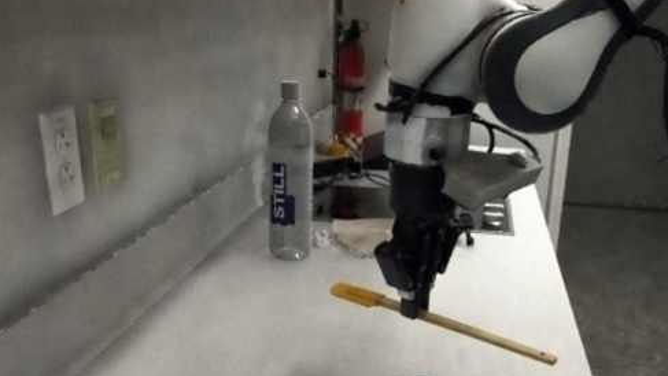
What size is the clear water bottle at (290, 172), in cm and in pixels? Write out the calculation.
Real span ≈ 26.0 cm
Edge pixels: (290, 101), (290, 260)
Span in pixels = 260 − 101 = 159 px
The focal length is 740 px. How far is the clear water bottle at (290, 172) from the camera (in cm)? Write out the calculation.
Distance = focal length × real span ÷ span in pixels = 740 × 26.0 ÷ 159 = 121.0 cm
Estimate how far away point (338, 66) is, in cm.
215.5
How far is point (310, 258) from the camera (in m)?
1.282
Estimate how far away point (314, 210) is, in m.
1.553
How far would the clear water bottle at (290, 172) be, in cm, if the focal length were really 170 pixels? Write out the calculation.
Distance = focal length × real span ÷ span in pixels = 170 × 26.0 ÷ 159 = 27.8 cm
